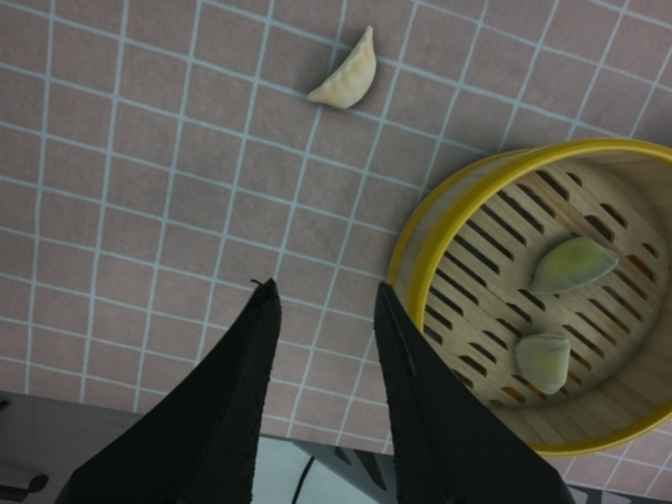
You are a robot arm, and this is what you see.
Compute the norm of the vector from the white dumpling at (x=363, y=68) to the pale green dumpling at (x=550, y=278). about 19.1 centimetres
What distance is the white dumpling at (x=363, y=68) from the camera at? about 18.1 centimetres
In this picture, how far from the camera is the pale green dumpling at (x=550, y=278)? about 19.7 centimetres
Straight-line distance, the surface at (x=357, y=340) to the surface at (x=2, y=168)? about 30.5 centimetres
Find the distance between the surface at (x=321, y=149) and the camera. about 21.3 centimetres
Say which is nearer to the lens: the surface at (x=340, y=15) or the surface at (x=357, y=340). the surface at (x=340, y=15)
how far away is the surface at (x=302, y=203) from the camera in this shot about 22.1 centimetres
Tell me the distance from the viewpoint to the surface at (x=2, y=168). about 21.0 centimetres
